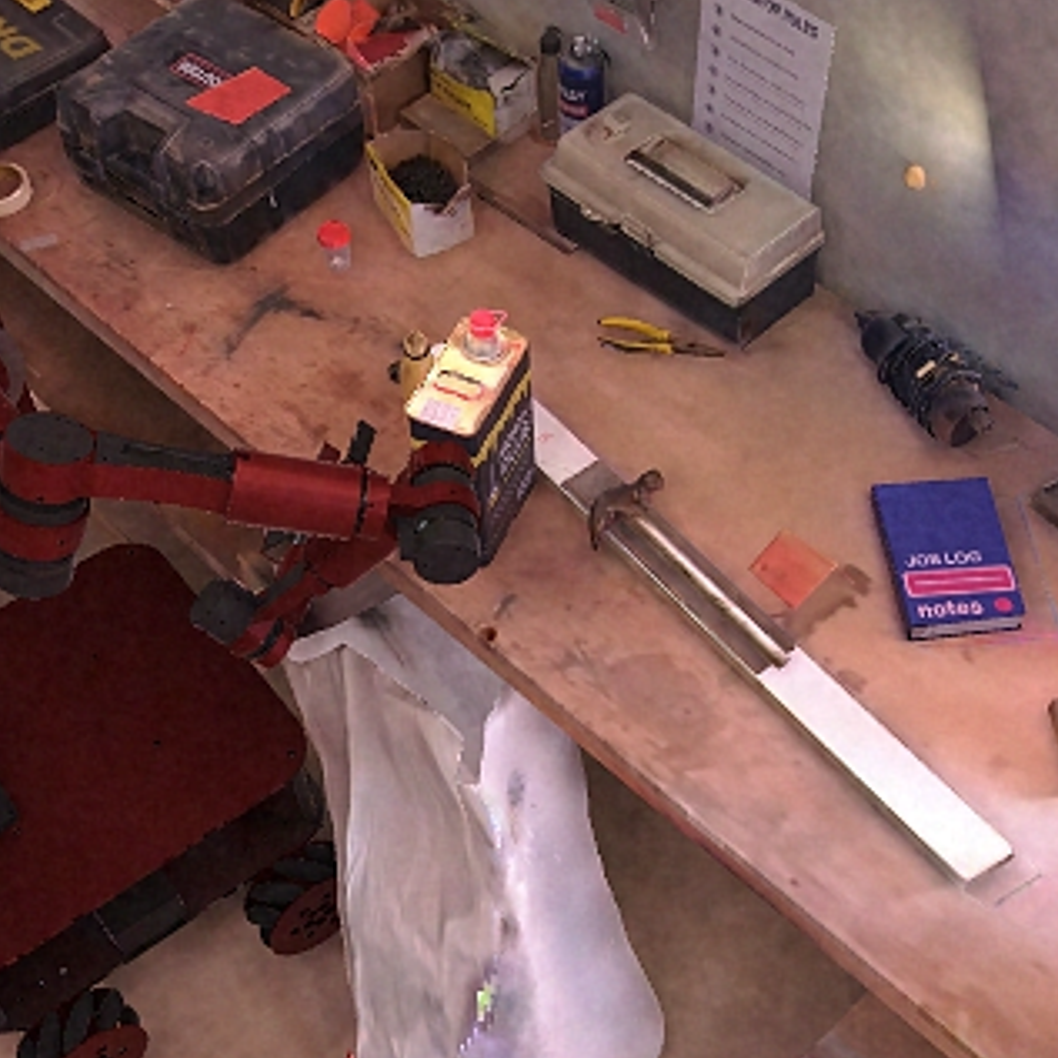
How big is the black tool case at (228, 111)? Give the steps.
True size ≈ 37.4 cm
Edge pixels: (110, 201), (319, 44)
Apparent size = sqrt((319 - 110)^2 + (201 - 44)^2) = 261 px
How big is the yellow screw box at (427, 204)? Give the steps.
True size ≈ 19.1 cm
Edge pixels: (402, 127), (443, 250)
Apparent size = sqrt((443 - 402)^2 + (250 - 127)^2) = 130 px
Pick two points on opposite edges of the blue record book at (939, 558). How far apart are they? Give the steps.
True size ≈ 14.8 cm
Edge pixels: (888, 572), (1004, 542)
Apparent size = sqrt((1004 - 888)^2 + (572 - 542)^2) = 120 px
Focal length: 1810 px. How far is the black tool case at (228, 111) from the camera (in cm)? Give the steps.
Distance from the camera = focal length * true size / apparent size = 1810 * 37.4 / 261 = 259.4 cm
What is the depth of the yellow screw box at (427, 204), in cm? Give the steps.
Distance from the camera = focal length * true size / apparent size = 1810 * 19.1 / 130 = 265.9 cm
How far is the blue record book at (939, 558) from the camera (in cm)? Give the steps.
Distance from the camera = focal length * true size / apparent size = 1810 * 14.8 / 120 = 223.2 cm
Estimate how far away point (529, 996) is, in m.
2.339
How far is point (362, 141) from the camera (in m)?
2.598
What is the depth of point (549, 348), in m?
2.404
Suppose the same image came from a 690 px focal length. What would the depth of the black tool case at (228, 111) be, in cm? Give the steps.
Distance from the camera = focal length * true size / apparent size = 690 * 37.4 / 261 = 98.9 cm
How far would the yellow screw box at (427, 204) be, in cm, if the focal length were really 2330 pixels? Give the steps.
Distance from the camera = focal length * true size / apparent size = 2330 * 19.1 / 130 = 342.3 cm
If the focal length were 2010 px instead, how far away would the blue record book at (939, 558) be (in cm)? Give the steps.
Distance from the camera = focal length * true size / apparent size = 2010 * 14.8 / 120 = 247.9 cm
